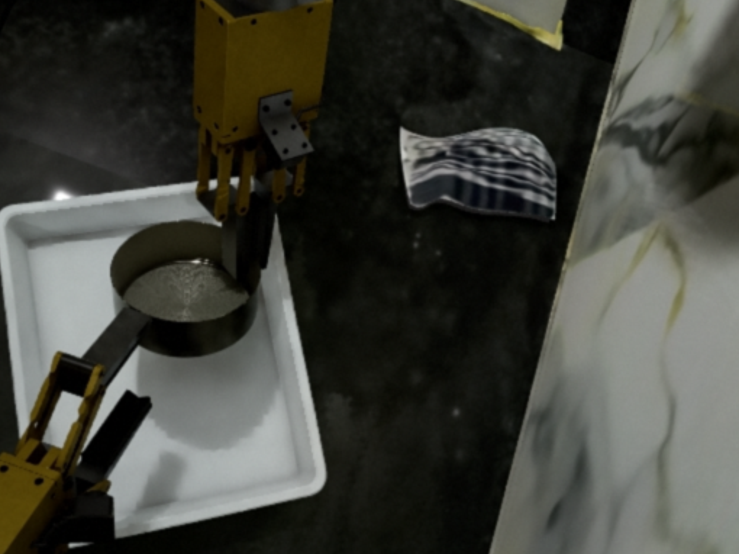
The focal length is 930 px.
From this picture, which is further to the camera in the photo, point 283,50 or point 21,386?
point 21,386

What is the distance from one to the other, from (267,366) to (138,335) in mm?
245

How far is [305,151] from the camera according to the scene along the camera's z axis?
650mm

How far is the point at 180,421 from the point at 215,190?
0.245m

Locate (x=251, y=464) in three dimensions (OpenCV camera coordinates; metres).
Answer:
(-0.107, 0.171, 0.849)

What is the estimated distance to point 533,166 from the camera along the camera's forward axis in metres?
0.964

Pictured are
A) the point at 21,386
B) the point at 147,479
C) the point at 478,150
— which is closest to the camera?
the point at 21,386

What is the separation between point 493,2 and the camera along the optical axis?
1023 millimetres

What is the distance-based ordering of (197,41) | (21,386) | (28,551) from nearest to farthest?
1. (28,551)
2. (197,41)
3. (21,386)

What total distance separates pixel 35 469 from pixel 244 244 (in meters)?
0.249

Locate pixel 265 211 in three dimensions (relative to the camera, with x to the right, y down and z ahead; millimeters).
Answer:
(-81, -52, 729)

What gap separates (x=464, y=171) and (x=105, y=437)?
44.9 centimetres

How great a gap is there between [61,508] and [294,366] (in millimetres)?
288

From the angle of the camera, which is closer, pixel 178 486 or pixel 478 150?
pixel 178 486

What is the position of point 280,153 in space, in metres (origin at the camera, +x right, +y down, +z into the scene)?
(-0.061, -0.085, 0.641)

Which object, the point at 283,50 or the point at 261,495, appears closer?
the point at 283,50

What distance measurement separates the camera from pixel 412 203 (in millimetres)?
926

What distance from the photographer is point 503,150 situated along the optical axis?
3.163 ft

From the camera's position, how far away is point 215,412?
2.797 ft

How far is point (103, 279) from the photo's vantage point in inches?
33.75

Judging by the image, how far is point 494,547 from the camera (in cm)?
88.2

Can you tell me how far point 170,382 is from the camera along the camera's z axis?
0.850 meters

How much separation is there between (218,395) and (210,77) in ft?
1.109
